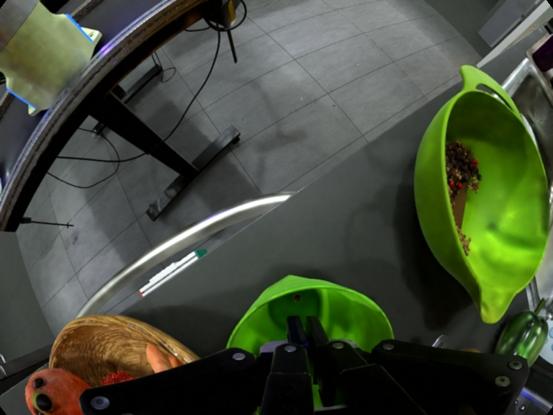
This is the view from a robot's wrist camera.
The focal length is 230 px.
> Give the sideways, vertical and forward/back distances from the fingertips to the curved silver handle at (x=138, y=263). In metres, please. Reply in plain English.
Travel 0.208 metres to the left, 0.007 metres up and 0.169 metres forward.
> With 0.04 metres more along my pointing direction, would I still be short of the green bowl at (x=511, y=220)? (Y/N)
Y
> Distance, please: fingertips to the green vegetable at (x=507, y=333). In metres, please. Reply in plain English.
The gap is 0.314 metres.
